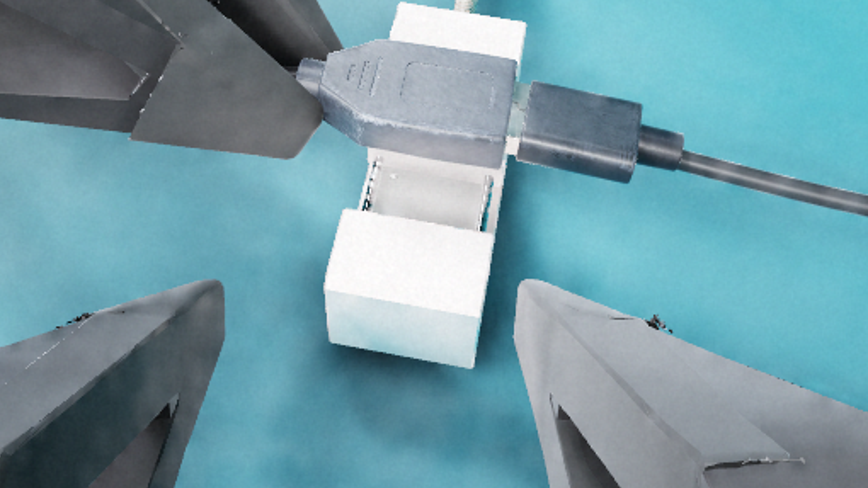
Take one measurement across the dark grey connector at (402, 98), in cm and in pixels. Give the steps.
Real size ≈ 1.8 cm
Edge pixels: (394, 152), (411, 42)
Size in pixels = √((411 - 394)² + (152 - 42)²) = 111 px
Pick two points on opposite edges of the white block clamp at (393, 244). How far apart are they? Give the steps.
Real size ≈ 2.4 cm
Edge pixels: (337, 235), (489, 261)
Size in pixels = √((489 - 337)² + (261 - 235)²) = 154 px
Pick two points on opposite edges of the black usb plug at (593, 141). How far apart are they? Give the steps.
Real size ≈ 1.3 cm
Edge pixels: (586, 175), (603, 95)
Size in pixels = √((603 - 586)² + (175 - 95)²) = 82 px
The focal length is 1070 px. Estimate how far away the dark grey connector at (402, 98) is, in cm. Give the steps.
Depth = focal length · real size / size in pixels = 1070 · 1.8 / 111 = 17.4 cm
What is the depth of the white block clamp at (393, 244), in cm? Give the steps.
Depth = focal length · real size / size in pixels = 1070 · 2.4 / 154 = 16.7 cm
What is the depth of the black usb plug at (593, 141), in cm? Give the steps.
Depth = focal length · real size / size in pixels = 1070 · 1.3 / 82 = 17.0 cm
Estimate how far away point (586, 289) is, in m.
0.193
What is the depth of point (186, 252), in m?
0.194
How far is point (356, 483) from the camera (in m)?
0.170
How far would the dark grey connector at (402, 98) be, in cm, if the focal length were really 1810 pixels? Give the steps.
Depth = focal length · real size / size in pixels = 1810 · 1.8 / 111 = 29.4 cm
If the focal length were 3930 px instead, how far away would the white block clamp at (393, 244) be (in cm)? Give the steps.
Depth = focal length · real size / size in pixels = 3930 · 2.4 / 154 = 61.2 cm
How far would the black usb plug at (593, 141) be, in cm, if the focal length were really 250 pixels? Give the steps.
Depth = focal length · real size / size in pixels = 250 · 1.3 / 82 = 4.0 cm
